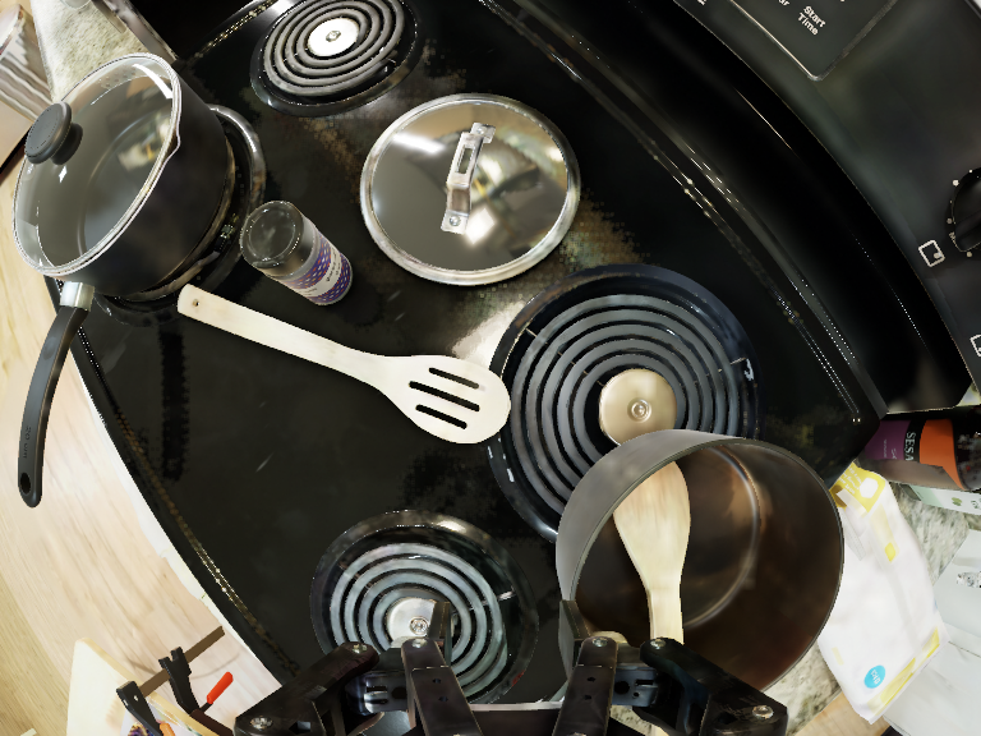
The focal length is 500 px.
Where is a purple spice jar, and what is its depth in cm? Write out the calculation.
Location: (331, 279)
Edges: (297, 292), (334, 246)
Size in the image = √((334 - 297)² + (292 - 246)²) = 59 px
True size ≈ 4.2 cm
Distance = focal length × true size / size in the image = 500 × 4.2 / 59 = 35.6 cm
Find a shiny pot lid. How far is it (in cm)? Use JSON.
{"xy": [445, 217], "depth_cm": 36.7}
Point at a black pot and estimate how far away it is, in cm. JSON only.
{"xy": [188, 188], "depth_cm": 32.5}
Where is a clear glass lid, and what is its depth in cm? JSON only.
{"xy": [115, 141], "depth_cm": 27.5}
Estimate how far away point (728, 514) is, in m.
0.348
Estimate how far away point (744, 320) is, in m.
0.377
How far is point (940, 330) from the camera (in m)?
0.279
